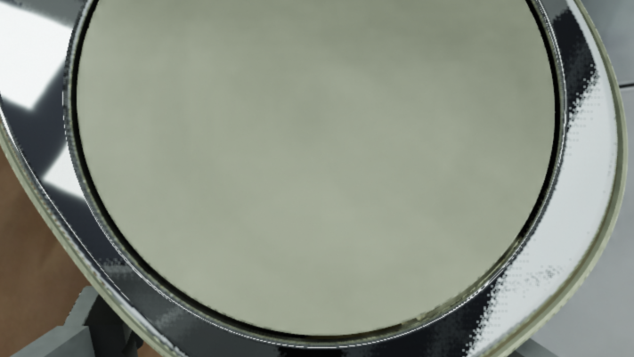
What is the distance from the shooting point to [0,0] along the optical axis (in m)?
0.111

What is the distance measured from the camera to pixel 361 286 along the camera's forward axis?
106 millimetres

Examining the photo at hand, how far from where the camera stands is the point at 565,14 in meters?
0.118

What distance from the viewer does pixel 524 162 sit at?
0.368 ft

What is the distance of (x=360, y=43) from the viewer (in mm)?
115

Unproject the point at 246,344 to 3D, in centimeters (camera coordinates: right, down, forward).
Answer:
(-1.4, 3.2, 10.3)

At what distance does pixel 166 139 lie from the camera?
0.109 metres

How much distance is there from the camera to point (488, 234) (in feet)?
0.359

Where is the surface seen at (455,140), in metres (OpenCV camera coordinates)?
(0.029, -0.008, 0.112)

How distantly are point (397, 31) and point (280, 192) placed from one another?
43mm

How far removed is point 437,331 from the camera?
106mm

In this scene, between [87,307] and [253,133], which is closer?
[253,133]

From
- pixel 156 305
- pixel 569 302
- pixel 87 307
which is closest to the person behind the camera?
pixel 156 305

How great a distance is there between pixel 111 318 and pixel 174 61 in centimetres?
6.5

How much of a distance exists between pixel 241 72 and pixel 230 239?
35 mm

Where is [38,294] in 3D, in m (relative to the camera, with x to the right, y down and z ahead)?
(-0.136, 0.057, 0.253)

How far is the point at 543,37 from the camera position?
0.120 metres

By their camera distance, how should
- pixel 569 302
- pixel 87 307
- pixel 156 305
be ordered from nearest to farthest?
pixel 156 305
pixel 87 307
pixel 569 302

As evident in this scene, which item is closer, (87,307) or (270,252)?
(270,252)

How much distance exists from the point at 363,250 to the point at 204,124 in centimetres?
4.2

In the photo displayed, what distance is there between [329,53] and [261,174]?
30mm

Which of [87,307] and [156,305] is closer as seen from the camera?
[156,305]

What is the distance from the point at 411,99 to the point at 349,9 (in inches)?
0.94
